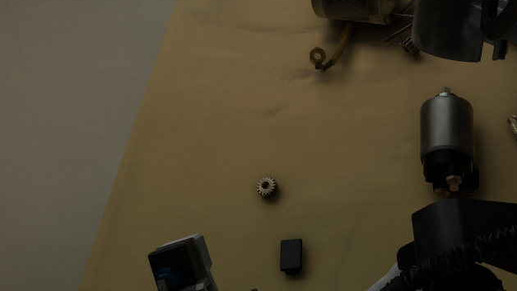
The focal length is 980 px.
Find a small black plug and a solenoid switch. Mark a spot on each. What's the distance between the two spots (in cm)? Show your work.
Small black plug: at (294, 257), depth ≈ 92.3 cm
Solenoid switch: at (456, 126), depth ≈ 90.2 cm
Gap across the image ≈ 19.2 cm
Depth gap = 92.3 - 90.2 = 2.1 cm
Distance = sqrt(gap across the image^2 + depth gap^2) = sqrt(19.2^2 + 2.1^2) = 19.3 cm
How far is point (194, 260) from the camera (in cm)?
68.7
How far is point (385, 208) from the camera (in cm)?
93.2
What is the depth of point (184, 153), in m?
1.054
